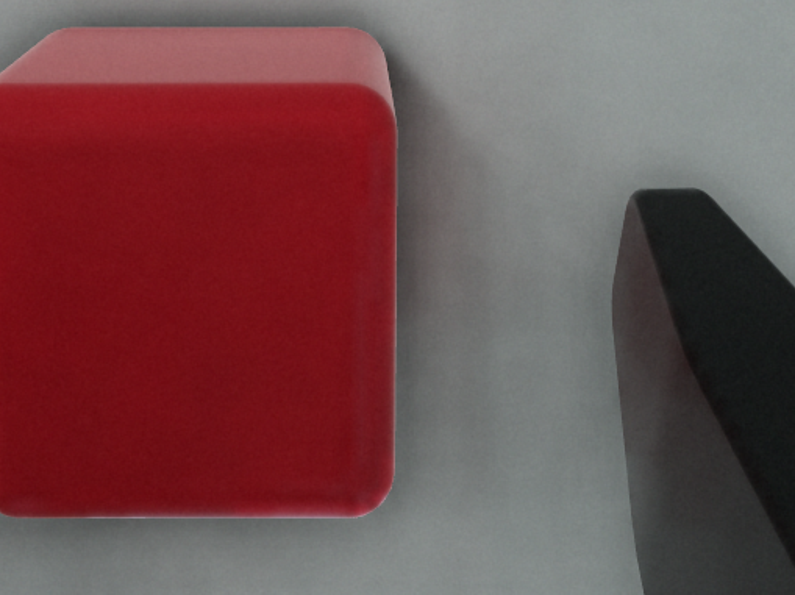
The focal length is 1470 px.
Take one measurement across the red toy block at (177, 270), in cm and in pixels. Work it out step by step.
True span ≈ 3.1 cm
Edges: (177, 28), (177, 518)
Span in pixels = 518 - 28 = 490 px
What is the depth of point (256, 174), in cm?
8.2
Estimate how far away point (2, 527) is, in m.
0.114
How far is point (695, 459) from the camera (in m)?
0.070
